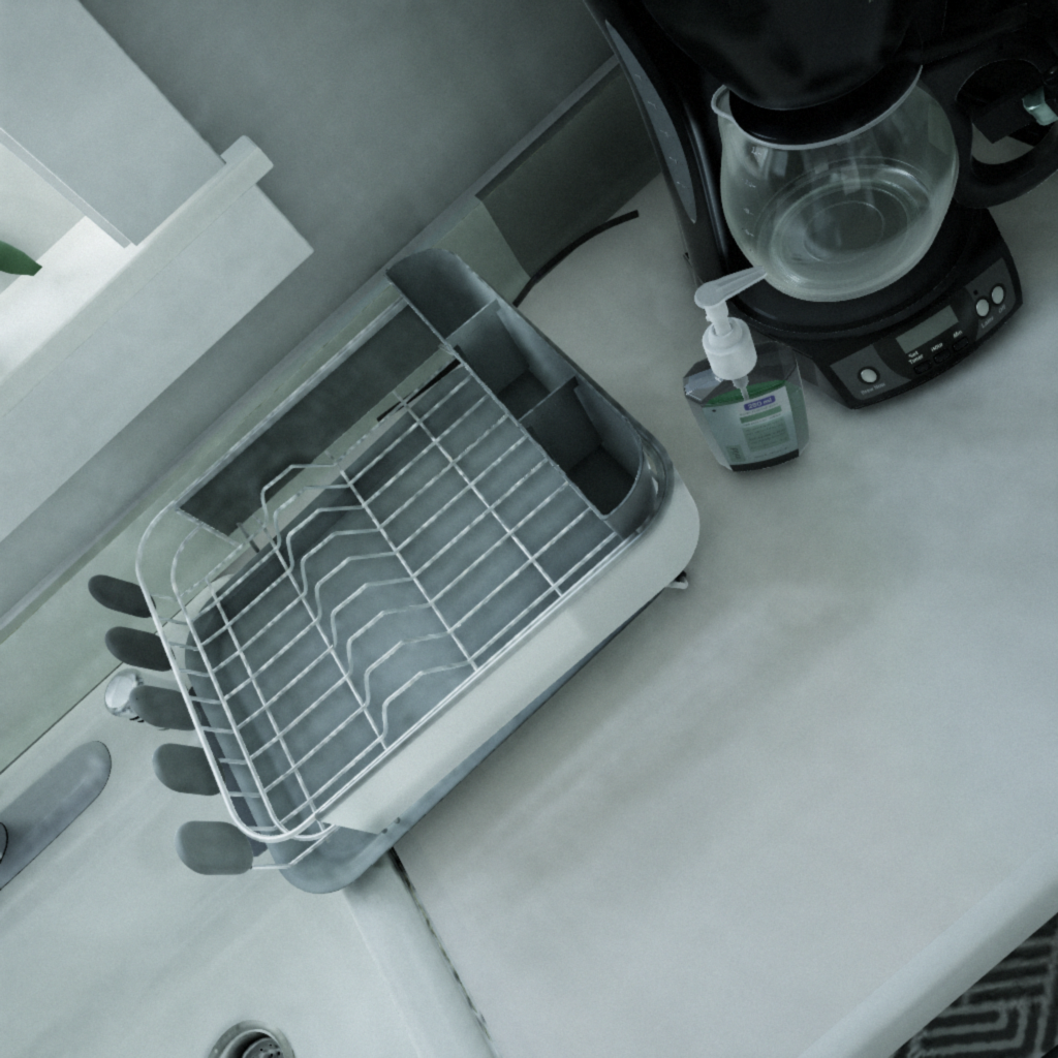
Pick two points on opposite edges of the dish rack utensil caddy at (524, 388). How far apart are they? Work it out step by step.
Physical span: about 5.1 cm
Edges: (502, 408), (561, 355)
Apparent span = sqrt((561 - 502)^2 + (408 - 355)^2) = 79 px
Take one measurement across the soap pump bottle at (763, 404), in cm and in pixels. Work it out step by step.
Physical span: about 7.2 cm
Edges: (697, 424), (803, 393)
Apparent span = sqrt((803 - 697)^2 + (424 - 393)^2) = 110 px
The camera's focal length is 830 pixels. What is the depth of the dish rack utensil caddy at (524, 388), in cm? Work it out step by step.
Depth = focal length * physical span / apparent span = 830 * 5.1 / 79 = 53.6 cm
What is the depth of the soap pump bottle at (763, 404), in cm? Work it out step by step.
Depth = focal length * physical span / apparent span = 830 * 7.2 / 110 = 54.3 cm
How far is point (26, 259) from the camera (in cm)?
60.9
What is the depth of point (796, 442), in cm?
58.9
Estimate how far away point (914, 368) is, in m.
0.58
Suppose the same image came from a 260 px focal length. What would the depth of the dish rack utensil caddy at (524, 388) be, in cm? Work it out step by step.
Depth = focal length * physical span / apparent span = 260 * 5.1 / 79 = 16.8 cm
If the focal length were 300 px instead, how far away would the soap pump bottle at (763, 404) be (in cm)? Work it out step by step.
Depth = focal length * physical span / apparent span = 300 * 7.2 / 110 = 19.6 cm
